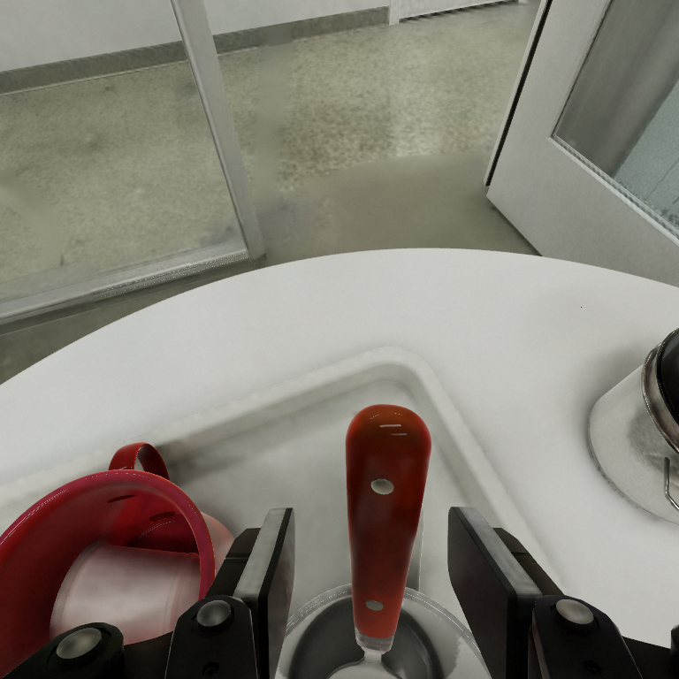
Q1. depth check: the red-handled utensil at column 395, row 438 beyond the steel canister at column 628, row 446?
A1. nope

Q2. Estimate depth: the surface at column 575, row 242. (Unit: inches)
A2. 46.7

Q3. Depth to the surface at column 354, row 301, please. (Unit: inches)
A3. 12.6

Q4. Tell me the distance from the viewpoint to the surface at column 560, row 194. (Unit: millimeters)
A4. 1181

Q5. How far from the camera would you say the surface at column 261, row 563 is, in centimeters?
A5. 7.9

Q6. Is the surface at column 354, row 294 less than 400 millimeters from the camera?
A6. yep

